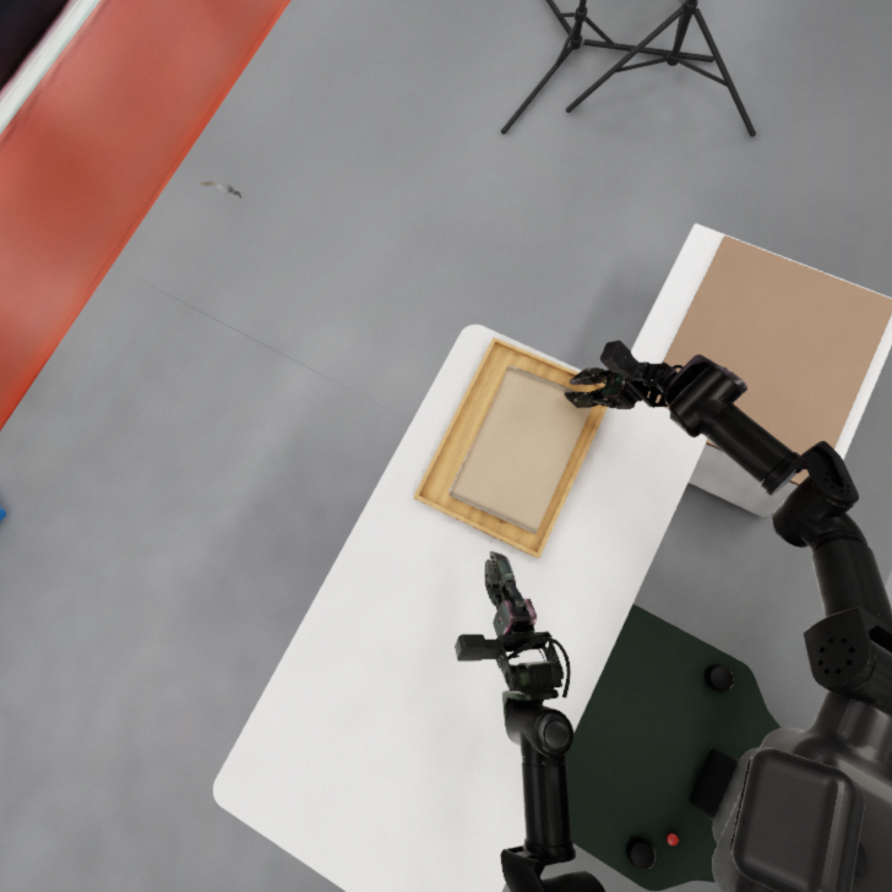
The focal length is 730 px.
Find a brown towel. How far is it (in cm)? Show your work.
Location: (518, 424)
Opposite edges: (491, 514), (550, 381)
Size in the image = √((550 - 491)² + (514 - 381)²) = 145 px
Real size ≈ 33.5 cm
Depth = focal length · real size / size in the image = 730 · 33.5 / 145 = 168.7 cm
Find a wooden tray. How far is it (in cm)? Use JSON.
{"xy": [472, 419], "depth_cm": 167.4}
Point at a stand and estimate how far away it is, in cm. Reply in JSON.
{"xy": [509, 124], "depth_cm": 277.9}
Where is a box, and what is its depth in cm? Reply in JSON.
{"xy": [681, 272], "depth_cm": 207.7}
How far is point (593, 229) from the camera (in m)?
2.640
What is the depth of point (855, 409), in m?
1.912
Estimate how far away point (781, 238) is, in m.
2.542
